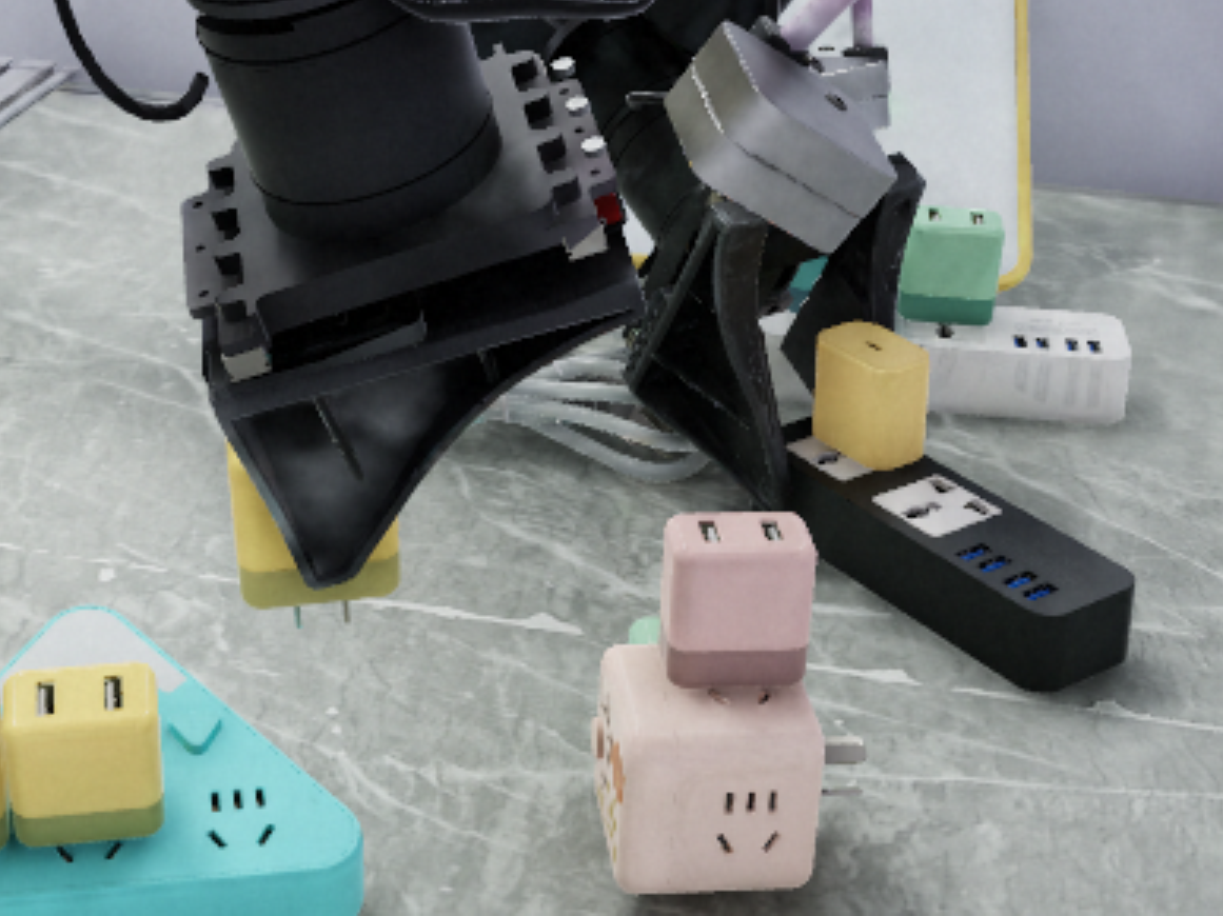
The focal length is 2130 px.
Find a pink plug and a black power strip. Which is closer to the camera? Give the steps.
Pink plug: at (706, 608), depth ≈ 60.8 cm
Black power strip: at (908, 529), depth ≈ 76.2 cm
Comparison: 60.8 < 76.2
Answer: pink plug
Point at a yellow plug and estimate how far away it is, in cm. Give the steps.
Pixel: (109, 728)
Edges: (75, 667), (90, 842)
Apparent span = √((90 - 75)² + (842 - 667)²) = 176 px
True span ≈ 5.0 cm
Depth = focal length × true span / apparent span = 2130 × 5.0 / 176 = 60.5 cm
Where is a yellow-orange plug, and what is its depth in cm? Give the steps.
Pixel: (857, 361)
Edges: (864, 466), (876, 325)
Apparent span = √((876 - 864)² + (466 - 325)²) = 142 px
True span ≈ 5.4 cm
Depth = focal length × true span / apparent span = 2130 × 5.4 / 142 = 81.0 cm
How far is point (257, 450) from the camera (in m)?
0.497
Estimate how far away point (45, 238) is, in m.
1.078
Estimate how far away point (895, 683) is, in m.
0.730
